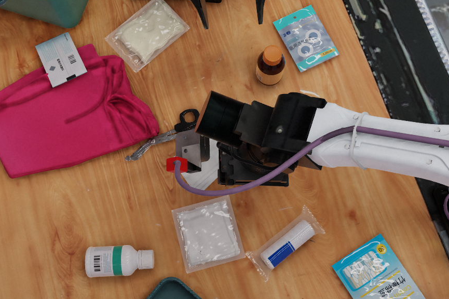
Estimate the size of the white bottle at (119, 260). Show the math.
Actual span ≈ 7.9 cm
Edge pixels: (85, 262), (139, 259)
Span in pixels = √((139 − 85)² + (262 − 259)²) = 54 px
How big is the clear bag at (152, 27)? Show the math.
Actual span ≈ 12.1 cm
Edge pixels: (119, 56), (174, 10)
Span in pixels = √((174 − 119)² + (56 − 10)²) = 72 px
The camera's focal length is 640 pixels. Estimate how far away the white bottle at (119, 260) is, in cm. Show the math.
Depth = focal length × actual span ÷ span in pixels = 640 × 7.9 ÷ 54 = 93.6 cm
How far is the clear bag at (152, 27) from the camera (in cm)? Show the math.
Depth = focal length × actual span ÷ span in pixels = 640 × 12.1 ÷ 72 = 107.6 cm
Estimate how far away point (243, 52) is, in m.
1.095
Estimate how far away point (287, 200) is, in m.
1.021
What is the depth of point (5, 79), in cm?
108.7
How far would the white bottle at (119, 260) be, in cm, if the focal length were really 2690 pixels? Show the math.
Depth = focal length × actual span ÷ span in pixels = 2690 × 7.9 ÷ 54 = 393.5 cm
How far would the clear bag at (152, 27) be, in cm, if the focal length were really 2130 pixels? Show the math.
Depth = focal length × actual span ÷ span in pixels = 2130 × 12.1 ÷ 72 = 358.0 cm
